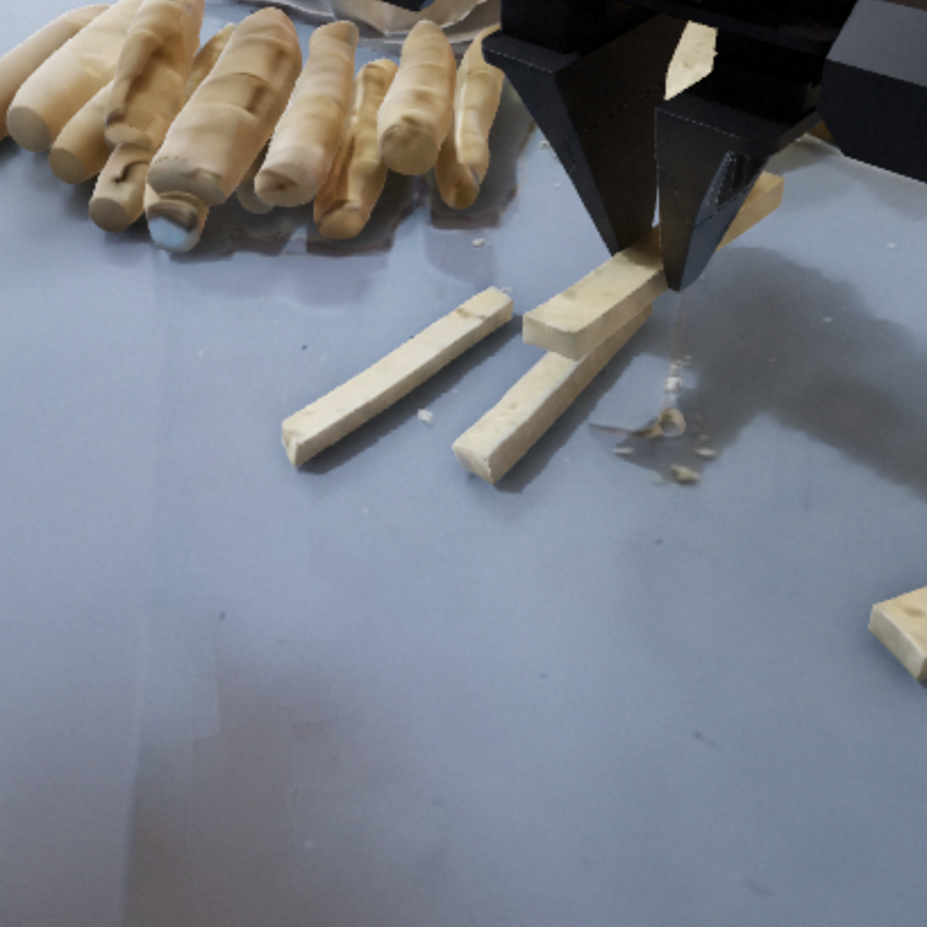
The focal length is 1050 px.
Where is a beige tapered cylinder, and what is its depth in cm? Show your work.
Location: (144, 105)
Endpoints: (125, 42), (192, 58)
Size in the image = √((192 − 125)² + (58 − 42)²) = 69 px
Real size ≈ 3.0 cm
Distance = focal length × real size ÷ size in the image = 1050 × 3.0 ÷ 69 = 45.7 cm
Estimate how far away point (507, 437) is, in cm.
30.3
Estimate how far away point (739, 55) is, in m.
0.24
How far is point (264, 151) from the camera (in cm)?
41.8
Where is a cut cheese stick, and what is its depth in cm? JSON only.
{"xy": [585, 316], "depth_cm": 28.4}
